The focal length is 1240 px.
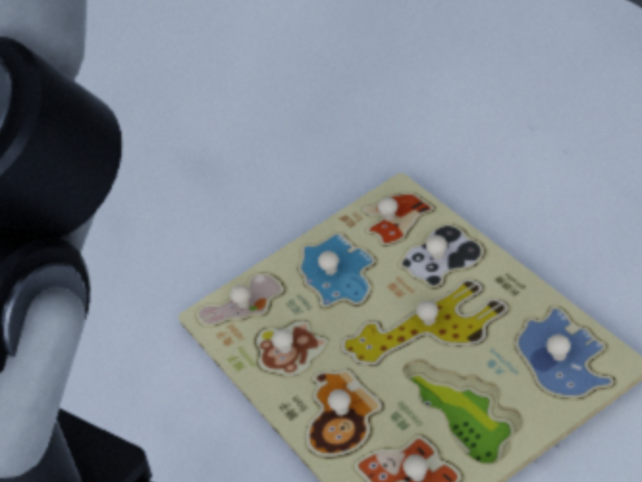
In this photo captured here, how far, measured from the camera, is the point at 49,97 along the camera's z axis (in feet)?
1.438

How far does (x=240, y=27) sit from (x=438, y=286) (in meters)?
0.336

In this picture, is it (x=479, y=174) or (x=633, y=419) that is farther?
(x=479, y=174)

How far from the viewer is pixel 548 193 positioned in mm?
792

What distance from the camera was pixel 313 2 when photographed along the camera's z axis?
988mm

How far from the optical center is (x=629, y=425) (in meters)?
0.663

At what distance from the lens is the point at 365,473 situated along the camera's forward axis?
2.184ft

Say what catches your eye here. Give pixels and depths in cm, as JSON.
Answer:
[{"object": "animal puzzle board", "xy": [488, 386], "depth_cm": 69.3}]

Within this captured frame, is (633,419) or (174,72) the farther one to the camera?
(174,72)

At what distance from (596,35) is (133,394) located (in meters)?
0.417

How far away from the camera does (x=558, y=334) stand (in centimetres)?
69.0

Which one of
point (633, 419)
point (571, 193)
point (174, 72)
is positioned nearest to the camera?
point (633, 419)

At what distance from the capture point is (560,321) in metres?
0.712

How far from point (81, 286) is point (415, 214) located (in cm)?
35.3

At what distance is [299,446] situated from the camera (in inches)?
27.00

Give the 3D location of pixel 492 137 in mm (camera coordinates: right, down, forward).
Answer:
(114, -69, 838)

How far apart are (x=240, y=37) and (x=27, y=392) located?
1.842ft

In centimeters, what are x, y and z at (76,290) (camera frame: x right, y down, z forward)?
(-9.5, 1.9, 47.4)
